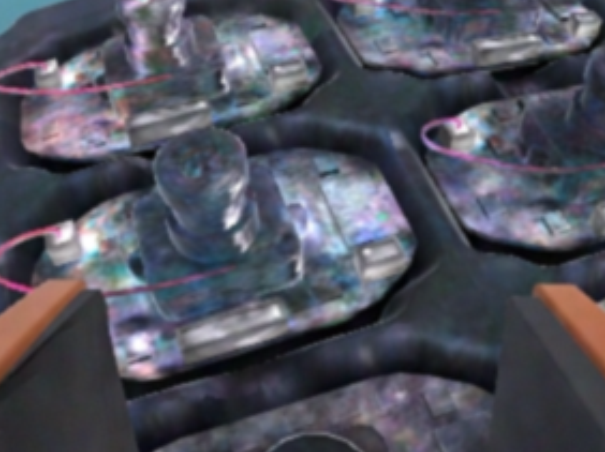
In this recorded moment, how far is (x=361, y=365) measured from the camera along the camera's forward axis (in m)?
0.099

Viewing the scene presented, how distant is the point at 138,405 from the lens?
9.2 cm

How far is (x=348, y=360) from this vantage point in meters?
0.098

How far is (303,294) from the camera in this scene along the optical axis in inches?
4.24

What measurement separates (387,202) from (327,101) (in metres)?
0.026

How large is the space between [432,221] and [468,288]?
0.015 m

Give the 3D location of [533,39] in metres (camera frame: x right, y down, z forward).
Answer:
(0.054, -0.045, 0.143)

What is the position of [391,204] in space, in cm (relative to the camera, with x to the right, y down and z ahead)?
(1.6, -0.4, 11.9)

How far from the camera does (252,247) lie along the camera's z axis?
0.105 m

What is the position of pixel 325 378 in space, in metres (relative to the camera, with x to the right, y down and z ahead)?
(0.003, 0.023, 0.098)

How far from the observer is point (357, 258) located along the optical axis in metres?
0.107

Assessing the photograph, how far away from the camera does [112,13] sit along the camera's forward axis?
155 millimetres

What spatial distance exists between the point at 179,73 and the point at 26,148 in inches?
1.45

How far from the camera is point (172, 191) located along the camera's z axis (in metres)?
0.091

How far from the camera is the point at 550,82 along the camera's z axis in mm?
142
